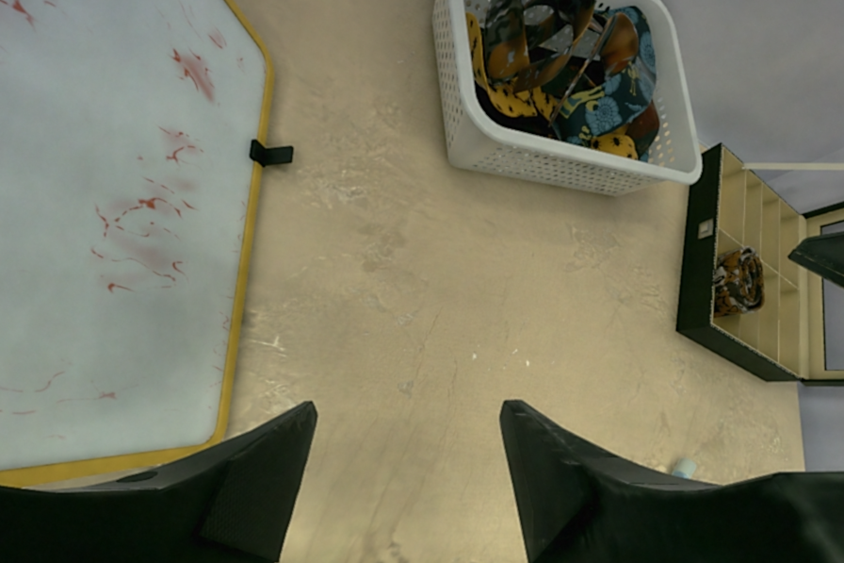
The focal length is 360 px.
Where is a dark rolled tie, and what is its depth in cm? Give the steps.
Pixel: (742, 289)
Edge pixels: (738, 249), (738, 314)
Size in pixels = 314 - 249 = 65 px
Real size: about 9.5 cm
Depth = focal length * real size / size in pixels = 360 * 9.5 / 65 = 52.6 cm
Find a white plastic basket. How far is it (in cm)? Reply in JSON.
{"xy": [473, 143], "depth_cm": 36.3}
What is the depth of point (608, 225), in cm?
52.3
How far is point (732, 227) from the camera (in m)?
0.607
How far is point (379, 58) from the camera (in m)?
0.400
